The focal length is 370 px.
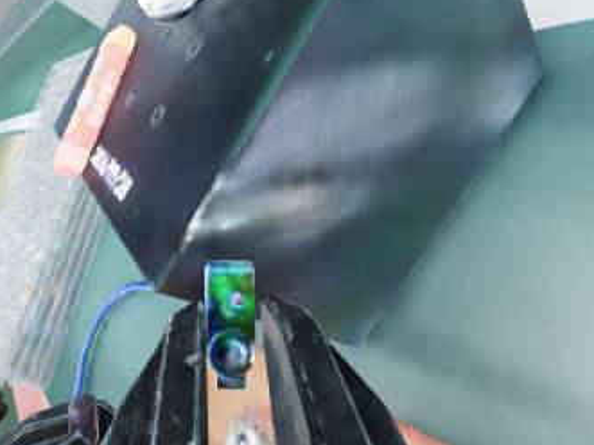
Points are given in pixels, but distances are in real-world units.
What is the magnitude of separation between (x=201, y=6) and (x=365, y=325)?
0.15 meters

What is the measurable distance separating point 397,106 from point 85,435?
14.1cm

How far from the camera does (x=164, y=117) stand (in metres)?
0.12

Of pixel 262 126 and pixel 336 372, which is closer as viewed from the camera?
pixel 336 372

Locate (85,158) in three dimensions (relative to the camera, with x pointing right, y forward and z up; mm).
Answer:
(-99, 152, 30)

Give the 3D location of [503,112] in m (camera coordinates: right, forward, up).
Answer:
(0.078, 0.175, 0.047)

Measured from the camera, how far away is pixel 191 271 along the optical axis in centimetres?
10.1

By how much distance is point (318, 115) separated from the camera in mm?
107

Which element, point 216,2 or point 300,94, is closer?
point 300,94

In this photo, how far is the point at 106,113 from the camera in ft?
0.53

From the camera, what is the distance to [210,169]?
9.8 cm

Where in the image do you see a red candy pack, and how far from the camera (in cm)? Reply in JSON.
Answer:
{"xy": [76, 157], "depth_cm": 14.8}

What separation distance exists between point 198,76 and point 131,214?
0.05m

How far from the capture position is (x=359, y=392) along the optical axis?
0.234 feet

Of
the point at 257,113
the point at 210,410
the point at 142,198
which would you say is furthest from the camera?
the point at 210,410

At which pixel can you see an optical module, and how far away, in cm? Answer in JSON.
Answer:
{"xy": [225, 352], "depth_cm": 9.7}

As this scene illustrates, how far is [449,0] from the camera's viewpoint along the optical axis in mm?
122

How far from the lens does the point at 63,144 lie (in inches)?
6.04
